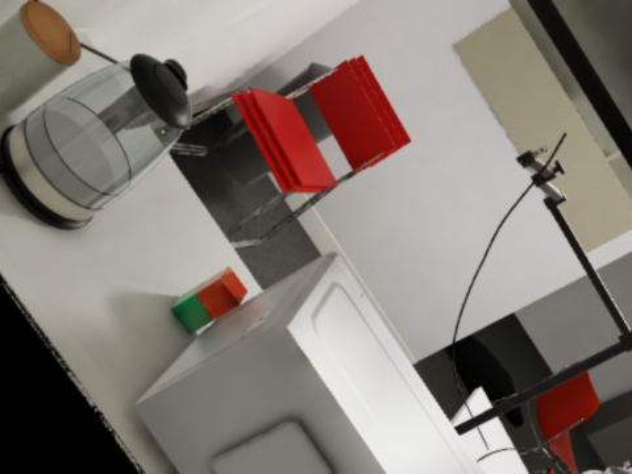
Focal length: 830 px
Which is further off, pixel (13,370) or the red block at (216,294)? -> The red block at (216,294)
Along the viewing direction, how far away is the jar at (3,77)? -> About 1085 millimeters
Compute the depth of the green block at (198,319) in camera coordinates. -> About 1244 millimeters
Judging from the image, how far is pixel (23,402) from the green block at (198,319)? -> About 302 millimeters
